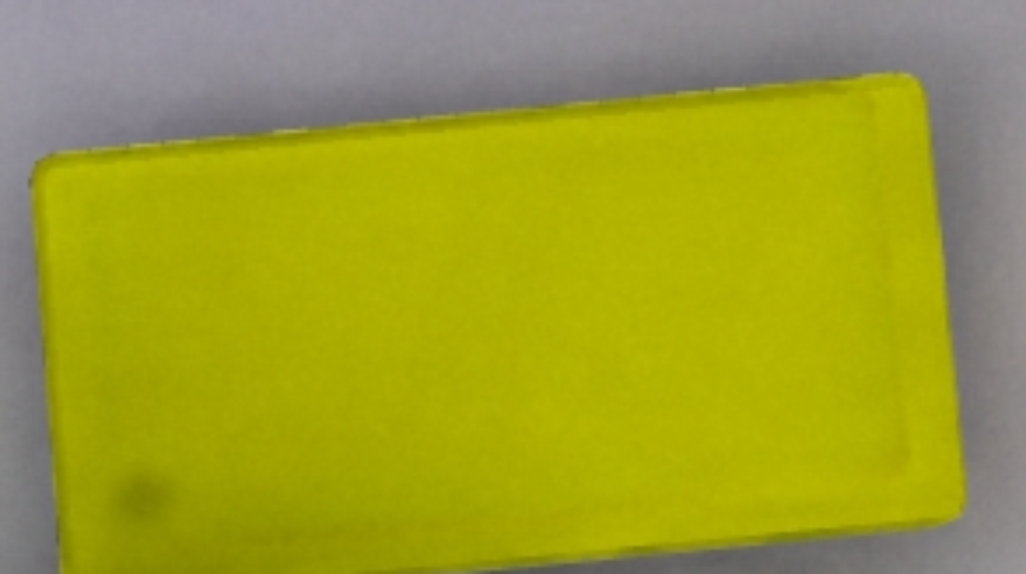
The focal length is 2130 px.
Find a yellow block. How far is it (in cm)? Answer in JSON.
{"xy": [449, 376], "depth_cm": 14.0}
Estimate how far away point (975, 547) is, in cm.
15.1
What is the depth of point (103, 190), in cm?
14.0
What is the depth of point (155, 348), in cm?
14.0
